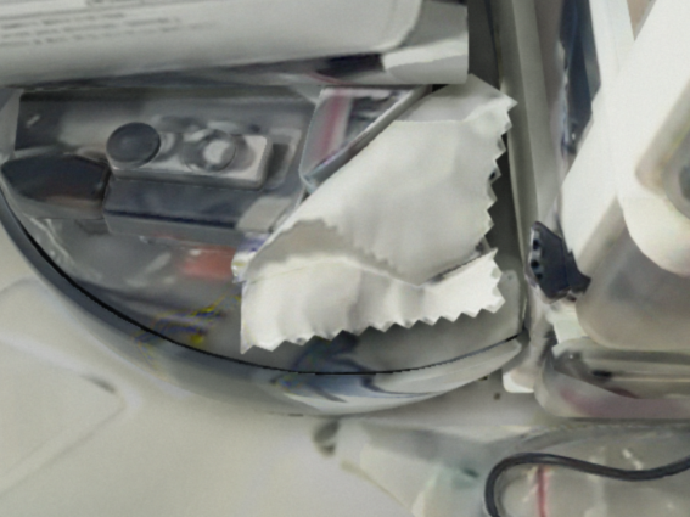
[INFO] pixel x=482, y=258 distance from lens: 22 centimetres
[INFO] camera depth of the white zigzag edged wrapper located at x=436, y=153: 22 centimetres
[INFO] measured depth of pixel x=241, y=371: 23 centimetres
